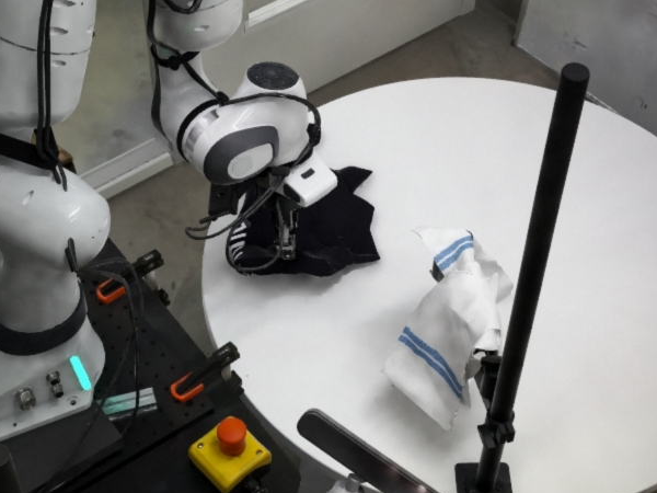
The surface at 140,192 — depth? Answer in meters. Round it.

3.1 m

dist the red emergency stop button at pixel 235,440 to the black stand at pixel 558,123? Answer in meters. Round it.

0.6 m

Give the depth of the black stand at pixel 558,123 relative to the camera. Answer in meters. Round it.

1.2 m

